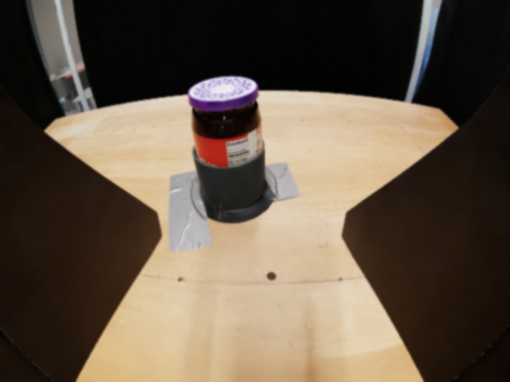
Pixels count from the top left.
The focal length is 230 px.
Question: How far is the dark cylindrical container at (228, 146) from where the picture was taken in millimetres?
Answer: 207

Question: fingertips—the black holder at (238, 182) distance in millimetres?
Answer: 151

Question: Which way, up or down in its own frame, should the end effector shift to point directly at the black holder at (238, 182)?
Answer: down

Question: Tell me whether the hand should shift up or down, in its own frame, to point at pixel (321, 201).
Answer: down

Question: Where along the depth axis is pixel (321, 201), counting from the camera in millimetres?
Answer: 280

